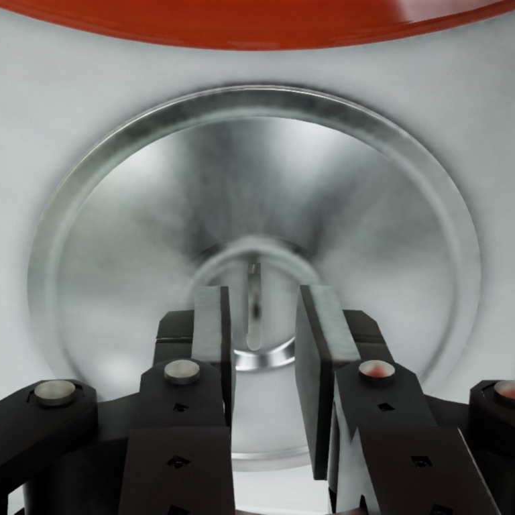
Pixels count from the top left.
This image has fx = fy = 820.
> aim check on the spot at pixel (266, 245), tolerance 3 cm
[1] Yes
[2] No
1
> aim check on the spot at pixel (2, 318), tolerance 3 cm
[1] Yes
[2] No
2
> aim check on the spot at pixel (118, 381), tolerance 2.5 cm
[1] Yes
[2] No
2
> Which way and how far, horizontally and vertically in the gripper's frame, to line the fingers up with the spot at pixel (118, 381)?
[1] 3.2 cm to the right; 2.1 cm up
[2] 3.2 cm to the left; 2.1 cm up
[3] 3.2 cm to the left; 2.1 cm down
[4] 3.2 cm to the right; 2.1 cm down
3
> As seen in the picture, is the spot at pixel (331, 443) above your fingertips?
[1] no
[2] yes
1
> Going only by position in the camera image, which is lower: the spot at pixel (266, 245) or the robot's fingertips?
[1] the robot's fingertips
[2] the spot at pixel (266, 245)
1
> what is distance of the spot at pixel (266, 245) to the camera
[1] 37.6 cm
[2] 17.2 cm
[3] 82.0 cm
2
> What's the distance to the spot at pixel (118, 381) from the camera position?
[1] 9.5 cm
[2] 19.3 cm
2
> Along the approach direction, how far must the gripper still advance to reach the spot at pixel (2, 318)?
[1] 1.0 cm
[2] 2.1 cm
2
